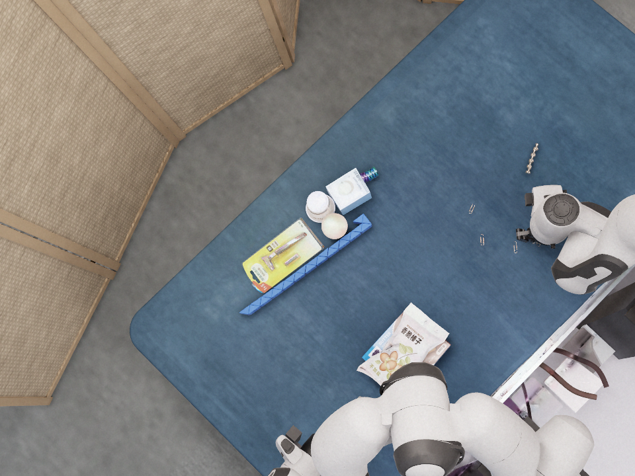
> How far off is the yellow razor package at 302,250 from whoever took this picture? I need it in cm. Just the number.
226
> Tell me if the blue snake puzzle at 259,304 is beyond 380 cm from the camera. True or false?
false
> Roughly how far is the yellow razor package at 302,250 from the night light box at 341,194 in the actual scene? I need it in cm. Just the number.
17
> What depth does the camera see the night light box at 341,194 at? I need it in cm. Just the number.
221
